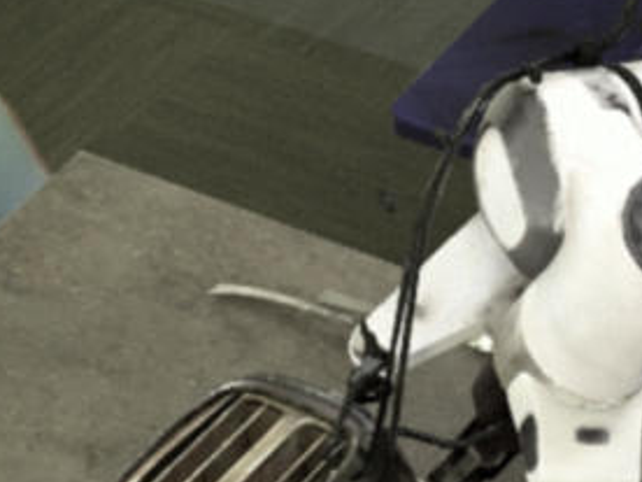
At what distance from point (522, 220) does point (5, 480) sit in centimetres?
47.3

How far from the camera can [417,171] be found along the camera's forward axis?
141.84 inches

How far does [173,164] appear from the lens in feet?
11.996

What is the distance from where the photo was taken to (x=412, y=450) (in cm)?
181.6

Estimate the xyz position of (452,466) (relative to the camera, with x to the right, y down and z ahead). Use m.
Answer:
(0.080, 0.137, 1.661)

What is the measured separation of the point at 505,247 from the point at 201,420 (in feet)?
0.679

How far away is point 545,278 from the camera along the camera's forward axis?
153.7cm

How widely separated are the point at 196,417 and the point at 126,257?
0.414 m

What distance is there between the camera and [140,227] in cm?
202.2

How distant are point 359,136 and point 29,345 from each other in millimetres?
1773

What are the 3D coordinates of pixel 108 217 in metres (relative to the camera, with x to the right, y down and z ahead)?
(-0.157, -0.017, 2.033)

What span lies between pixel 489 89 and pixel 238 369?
1.467 ft

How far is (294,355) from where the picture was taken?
189.9cm

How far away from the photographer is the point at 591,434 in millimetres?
1566

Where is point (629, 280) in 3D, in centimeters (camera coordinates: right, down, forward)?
(16.5, 2.1, 146.6)

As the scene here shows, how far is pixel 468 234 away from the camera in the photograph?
1.648 metres

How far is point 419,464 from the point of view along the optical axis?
180.6 centimetres
